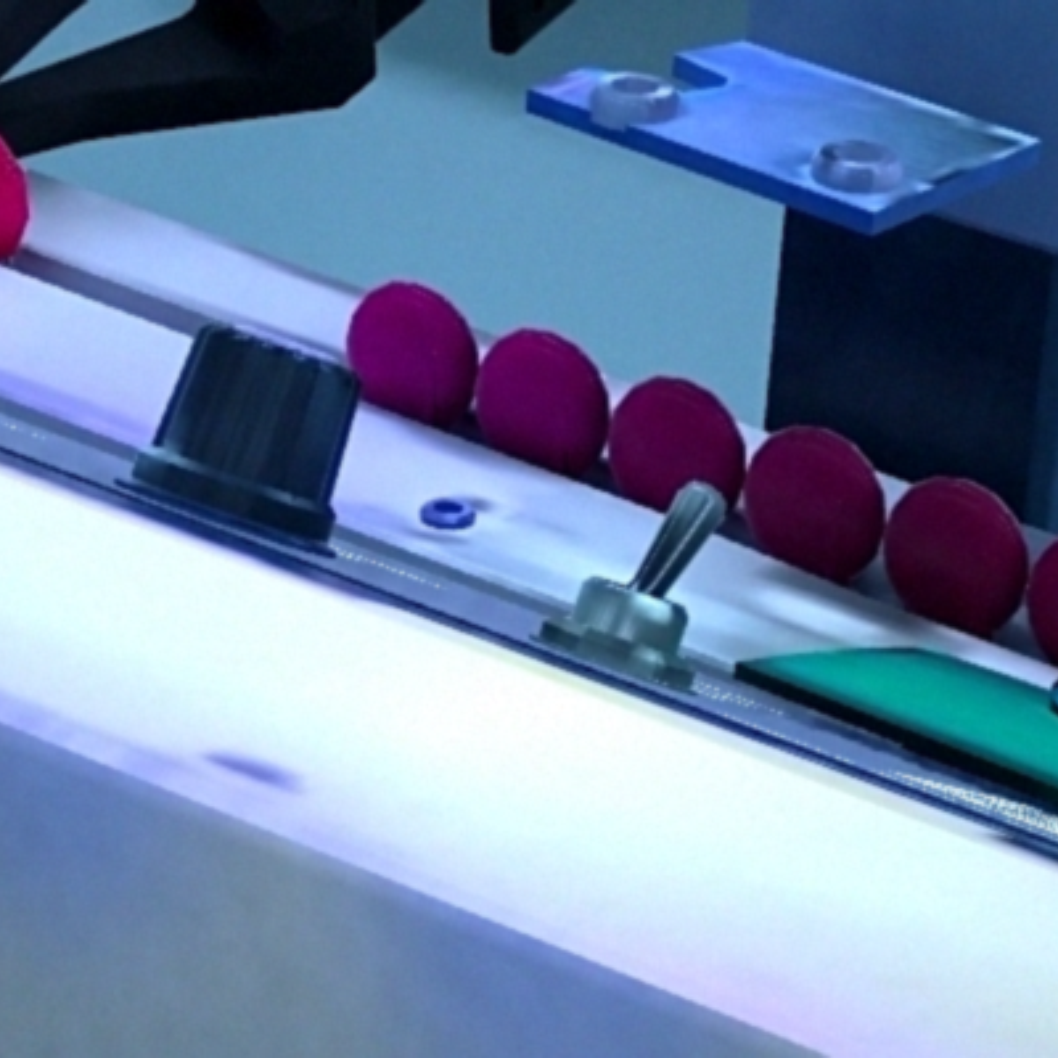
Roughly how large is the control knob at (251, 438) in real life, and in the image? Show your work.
True span: about 2.1 cm
Edge pixels: (227, 512), (285, 338)
Apparent span = sqrt((285 - 227)^2 + (512 - 338)^2) = 183 px
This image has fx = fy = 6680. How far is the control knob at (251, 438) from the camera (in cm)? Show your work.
Distance = focal length * true span / apparent span = 6680 * 2.1 / 183 = 76.7 cm
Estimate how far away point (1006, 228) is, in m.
0.822
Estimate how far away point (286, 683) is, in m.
0.663
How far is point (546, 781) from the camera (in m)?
0.647
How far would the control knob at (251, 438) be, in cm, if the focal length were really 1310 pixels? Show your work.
Distance = focal length * true span / apparent span = 1310 * 2.1 / 183 = 15.0 cm
